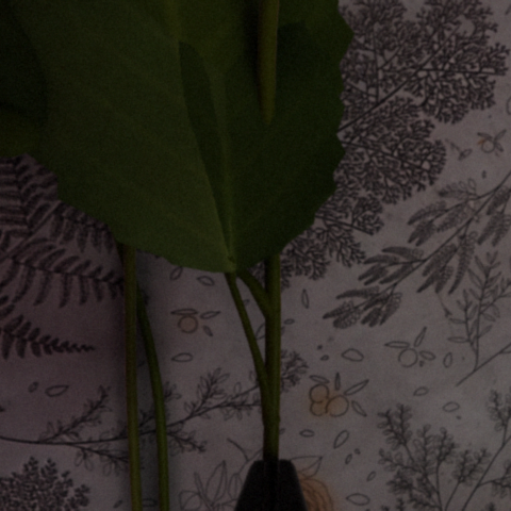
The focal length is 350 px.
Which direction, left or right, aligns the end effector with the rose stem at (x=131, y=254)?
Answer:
left
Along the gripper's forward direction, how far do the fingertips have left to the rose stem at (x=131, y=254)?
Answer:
~65 millimeters
